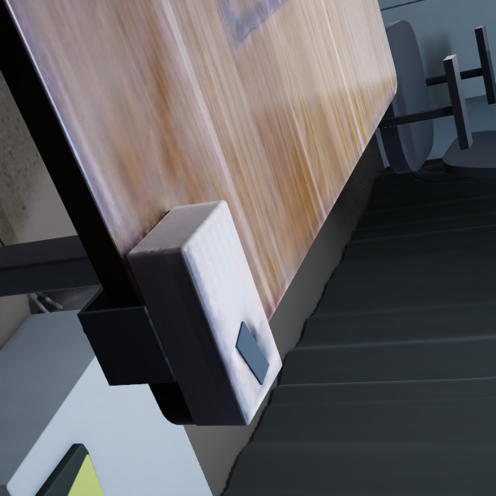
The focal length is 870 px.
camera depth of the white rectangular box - 54.6 cm
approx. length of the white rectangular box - 15.4 cm
